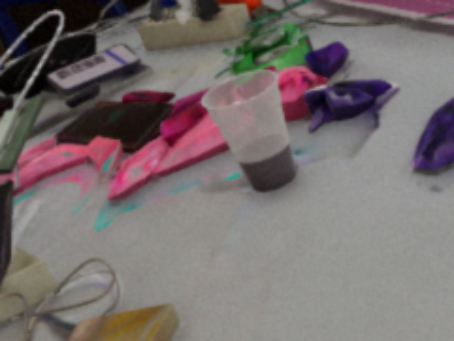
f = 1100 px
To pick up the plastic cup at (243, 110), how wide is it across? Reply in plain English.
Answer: Maybe 5.7 centimetres.
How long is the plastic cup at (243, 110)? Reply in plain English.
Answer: Maybe 11.1 centimetres.
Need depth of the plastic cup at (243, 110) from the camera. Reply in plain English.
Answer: The plastic cup at (243, 110) sits about 96.8 centimetres away.
